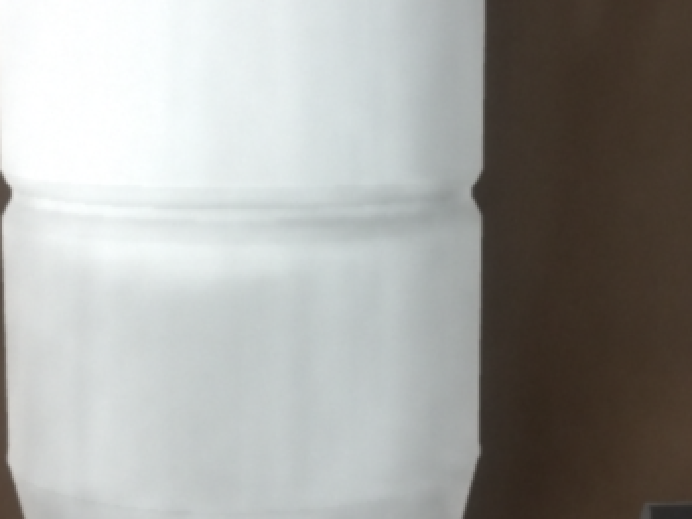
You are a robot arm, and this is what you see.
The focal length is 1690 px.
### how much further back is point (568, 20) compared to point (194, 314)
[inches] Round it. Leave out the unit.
2

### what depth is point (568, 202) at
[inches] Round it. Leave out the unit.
8

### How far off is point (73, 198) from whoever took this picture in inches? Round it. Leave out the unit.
6

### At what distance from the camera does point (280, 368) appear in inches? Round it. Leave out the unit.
6

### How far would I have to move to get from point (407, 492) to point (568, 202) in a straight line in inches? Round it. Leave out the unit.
2

